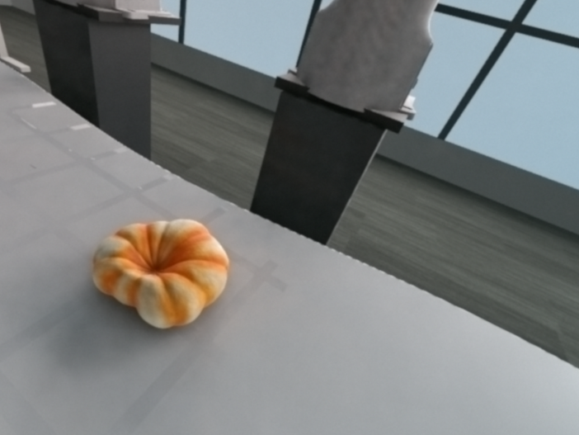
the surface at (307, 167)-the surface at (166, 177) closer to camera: surface at (166, 177)
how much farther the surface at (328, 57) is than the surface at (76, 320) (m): 0.175
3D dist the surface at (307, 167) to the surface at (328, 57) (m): 0.137
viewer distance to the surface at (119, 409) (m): 0.158
